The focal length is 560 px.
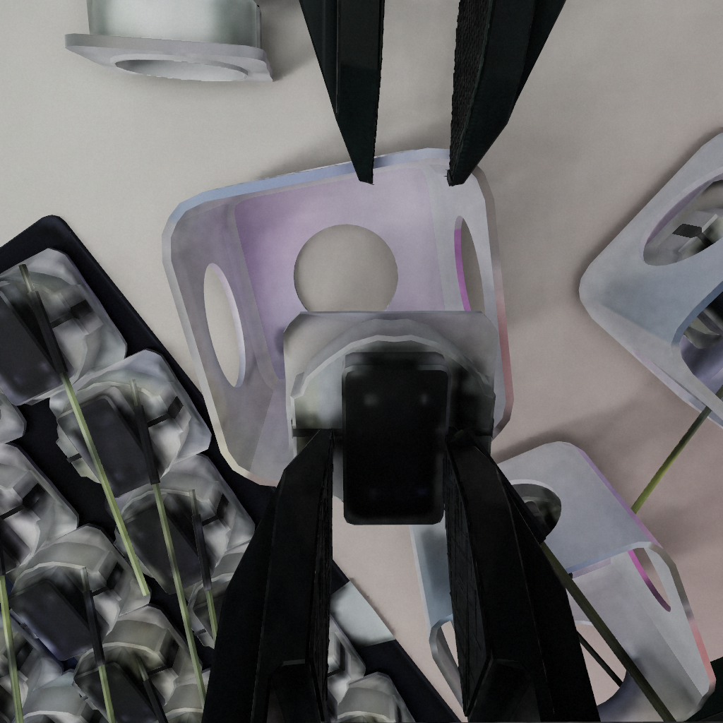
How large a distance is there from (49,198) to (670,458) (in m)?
0.24

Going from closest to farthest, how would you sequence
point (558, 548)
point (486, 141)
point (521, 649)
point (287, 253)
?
point (521, 649) < point (486, 141) < point (558, 548) < point (287, 253)

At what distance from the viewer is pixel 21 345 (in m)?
0.19

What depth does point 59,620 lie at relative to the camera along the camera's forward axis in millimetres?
231

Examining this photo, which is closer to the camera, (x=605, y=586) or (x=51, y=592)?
(x=51, y=592)

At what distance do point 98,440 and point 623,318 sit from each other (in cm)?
18.3

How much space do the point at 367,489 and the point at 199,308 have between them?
0.07 m

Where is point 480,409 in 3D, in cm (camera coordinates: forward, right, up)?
(12.5, 2.6, -1.1)

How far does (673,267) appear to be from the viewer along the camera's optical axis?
162 mm

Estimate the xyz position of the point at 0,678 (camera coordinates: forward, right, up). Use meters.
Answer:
(0.252, -0.161, -0.142)

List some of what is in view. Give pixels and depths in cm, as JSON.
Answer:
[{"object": "wired insert", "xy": [118, 413], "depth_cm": 20.0}]

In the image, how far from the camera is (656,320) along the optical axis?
156mm

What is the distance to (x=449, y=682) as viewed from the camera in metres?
0.19

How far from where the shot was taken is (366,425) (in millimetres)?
116

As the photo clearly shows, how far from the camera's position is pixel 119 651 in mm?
245

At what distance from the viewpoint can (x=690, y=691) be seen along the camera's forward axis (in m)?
0.20

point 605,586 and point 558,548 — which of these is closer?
point 558,548

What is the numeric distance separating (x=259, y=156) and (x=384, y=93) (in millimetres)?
49
